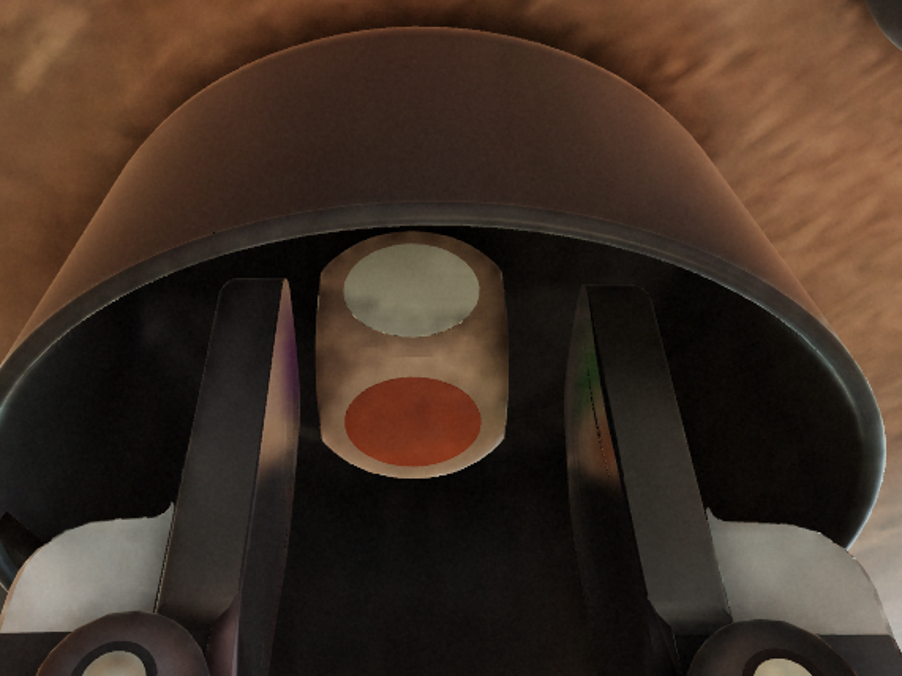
With respect to the gripper, is point (511,375) located on the left or on the right?
[a] left [b] right
b
Gripper aimed at point (793,68), within 0.7 in?
[a] No [b] Yes
a
What distance is point (511,375) from the camera at?
[a] 2 in [b] 5 in [c] 4 in [d] 3 in
b
